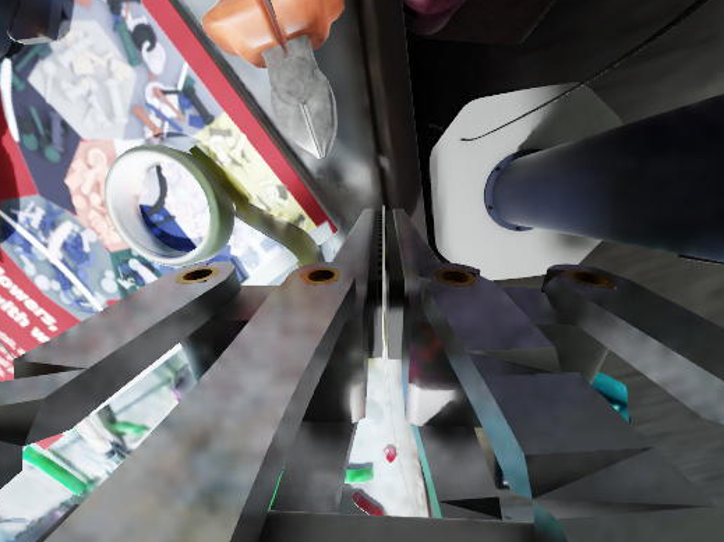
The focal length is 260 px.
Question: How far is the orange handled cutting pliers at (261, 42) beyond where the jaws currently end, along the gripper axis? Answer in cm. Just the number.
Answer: 1.7

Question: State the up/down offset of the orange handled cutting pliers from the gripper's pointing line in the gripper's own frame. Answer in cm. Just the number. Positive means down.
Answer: -6.9

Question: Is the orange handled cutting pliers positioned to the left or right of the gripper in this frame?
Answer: left

